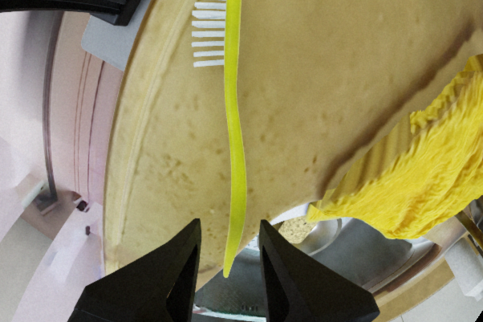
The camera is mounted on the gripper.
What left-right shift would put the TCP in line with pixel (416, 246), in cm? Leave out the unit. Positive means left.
-29.3

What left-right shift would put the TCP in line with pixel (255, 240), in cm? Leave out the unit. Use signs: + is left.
-5.4

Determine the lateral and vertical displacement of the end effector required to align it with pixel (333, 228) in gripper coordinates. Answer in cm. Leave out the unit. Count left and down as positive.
-20.6, 19.5

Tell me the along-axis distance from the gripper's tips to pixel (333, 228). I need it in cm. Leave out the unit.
19.3

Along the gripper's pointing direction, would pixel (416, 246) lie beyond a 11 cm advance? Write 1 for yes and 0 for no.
0

